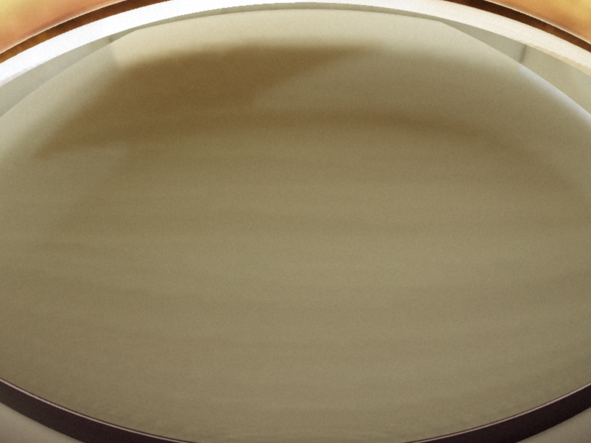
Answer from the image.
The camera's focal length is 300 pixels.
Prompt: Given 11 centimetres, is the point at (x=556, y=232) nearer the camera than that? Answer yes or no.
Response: Yes

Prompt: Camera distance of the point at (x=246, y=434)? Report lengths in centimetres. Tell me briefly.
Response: Around 2.7 centimetres.

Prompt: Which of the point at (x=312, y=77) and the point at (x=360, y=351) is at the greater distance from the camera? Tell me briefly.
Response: Farther: the point at (x=312, y=77)

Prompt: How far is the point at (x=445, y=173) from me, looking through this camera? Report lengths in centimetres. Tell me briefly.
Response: 5.9 centimetres, roughly.

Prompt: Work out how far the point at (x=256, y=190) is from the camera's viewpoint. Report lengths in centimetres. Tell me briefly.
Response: Looks like 5.5 centimetres.

